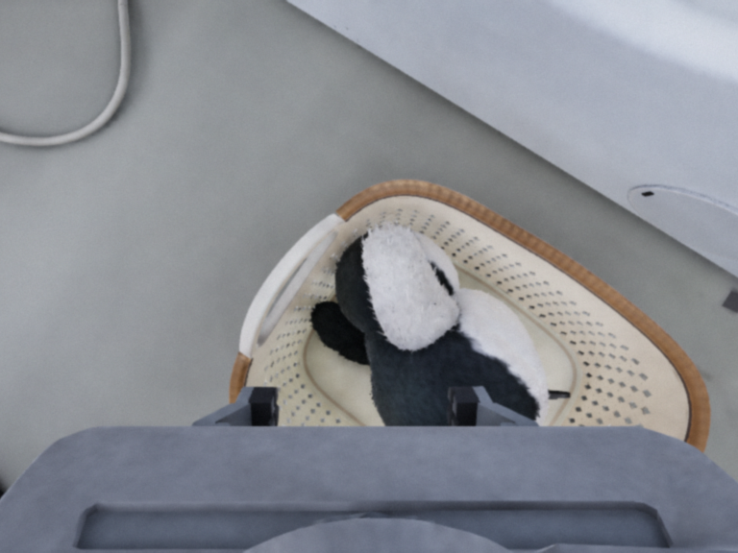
From where the picture was taken, the surface at (501,158) is about 0.48 meters away.
The real-world distance between the surface at (153,117) and the surface at (198,323) is approximately 0.21 meters.
distance from the surface at (244,305) to the surface at (248,213) is roughly 0.09 meters
Looking through the camera, the surface at (153,117) is about 0.49 meters away.
Relative to the camera, the surface at (328,157) sits at a depth of 0.48 meters.
The range from the camera to the surface at (244,305) is 0.48 meters.
